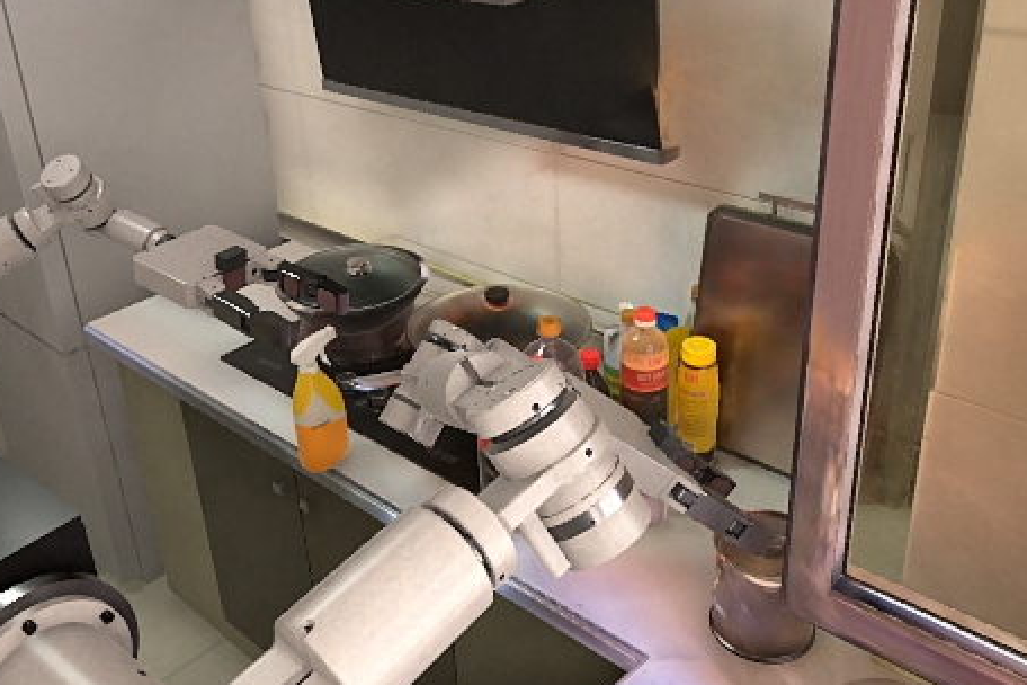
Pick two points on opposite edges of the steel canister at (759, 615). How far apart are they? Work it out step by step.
Real size: about 14.5 cm
Endpoints: (713, 585), (809, 648)
Size in pixels = sqrt((809 - 713)^2 + (648 - 585)^2) = 115 px
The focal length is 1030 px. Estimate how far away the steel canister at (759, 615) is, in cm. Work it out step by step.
Distance from the camera = focal length * real size / size in pixels = 1030 * 14.5 / 115 = 129.9 cm
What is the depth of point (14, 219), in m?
1.537
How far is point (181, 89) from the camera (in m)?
2.411
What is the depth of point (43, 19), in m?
2.141
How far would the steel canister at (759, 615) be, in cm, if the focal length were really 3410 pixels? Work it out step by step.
Distance from the camera = focal length * real size / size in pixels = 3410 * 14.5 / 115 = 430.0 cm
